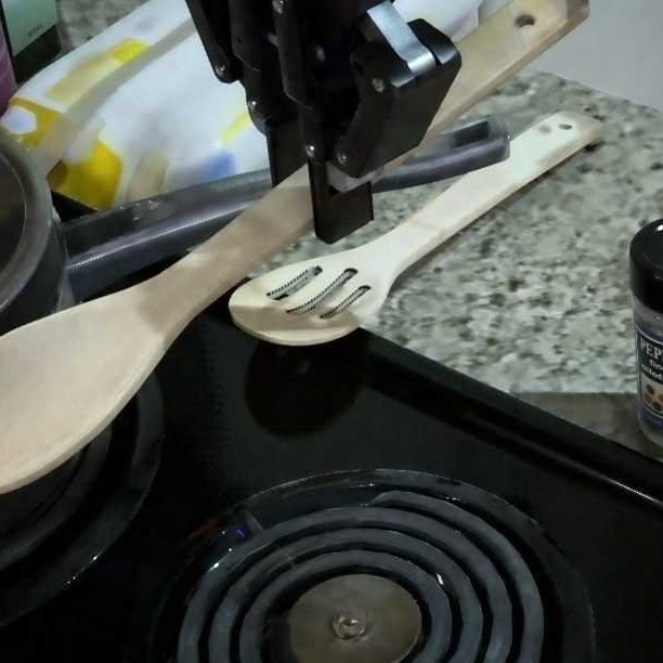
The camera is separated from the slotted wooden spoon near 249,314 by 36.1 inches.
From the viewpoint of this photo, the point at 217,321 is 37.8 inches away.
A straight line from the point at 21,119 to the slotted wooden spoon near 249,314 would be 9.5 inches long.
